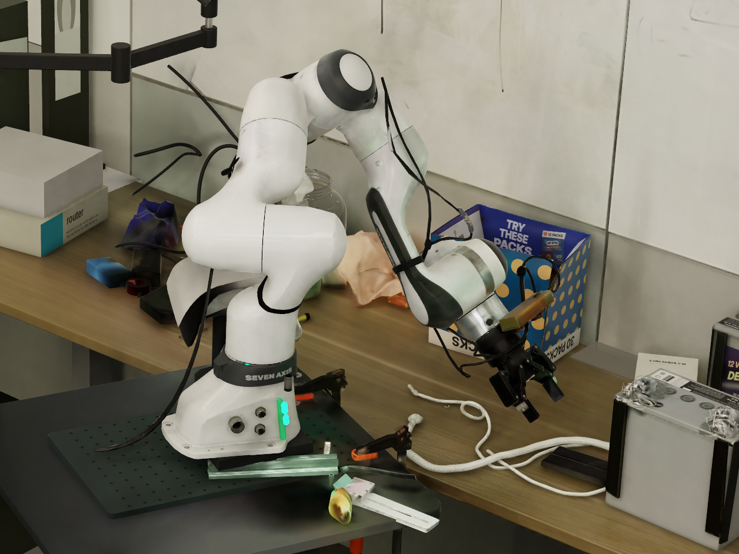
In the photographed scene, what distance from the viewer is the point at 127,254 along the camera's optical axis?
15.577 ft

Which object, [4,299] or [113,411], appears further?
[4,299]

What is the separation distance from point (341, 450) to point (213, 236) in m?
0.45

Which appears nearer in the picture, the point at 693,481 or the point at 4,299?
the point at 693,481

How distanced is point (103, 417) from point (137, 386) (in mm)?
128

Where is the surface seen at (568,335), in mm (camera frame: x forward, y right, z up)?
(4412, 375, -110)

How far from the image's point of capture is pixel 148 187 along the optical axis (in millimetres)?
5073

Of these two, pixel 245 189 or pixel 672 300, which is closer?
pixel 245 189

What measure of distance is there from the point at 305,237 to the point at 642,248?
953 millimetres

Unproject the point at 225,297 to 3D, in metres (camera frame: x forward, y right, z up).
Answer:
(3.929, -0.242, -0.034)

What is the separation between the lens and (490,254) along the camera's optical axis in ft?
12.87

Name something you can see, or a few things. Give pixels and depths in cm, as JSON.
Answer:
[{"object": "router box", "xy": [39, 237], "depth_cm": 469.9}, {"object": "black bar", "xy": [575, 468], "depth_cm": 399.4}, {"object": "white rope", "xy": [576, 440], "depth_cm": 408.4}, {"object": "white box", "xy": [25, 160], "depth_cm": 478.7}, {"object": "slotted white plate", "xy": [358, 486], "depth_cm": 371.2}, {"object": "grey box", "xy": [689, 466], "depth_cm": 377.7}]

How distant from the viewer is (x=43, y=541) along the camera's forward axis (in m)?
3.54

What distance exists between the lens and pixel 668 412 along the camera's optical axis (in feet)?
12.42

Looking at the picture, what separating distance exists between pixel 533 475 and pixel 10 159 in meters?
1.41

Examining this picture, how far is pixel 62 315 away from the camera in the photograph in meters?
4.48

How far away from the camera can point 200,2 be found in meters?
3.78

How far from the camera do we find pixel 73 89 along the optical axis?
5.07 meters
